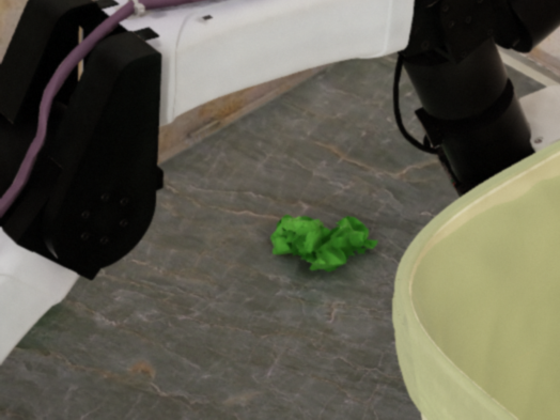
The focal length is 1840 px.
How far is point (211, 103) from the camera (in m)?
1.538
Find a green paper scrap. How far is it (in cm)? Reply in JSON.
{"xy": [293, 237], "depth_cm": 132.4}
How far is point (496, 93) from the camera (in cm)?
113.0
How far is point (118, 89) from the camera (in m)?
0.912
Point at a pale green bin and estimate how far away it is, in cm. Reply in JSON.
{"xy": [556, 169], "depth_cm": 94.0}
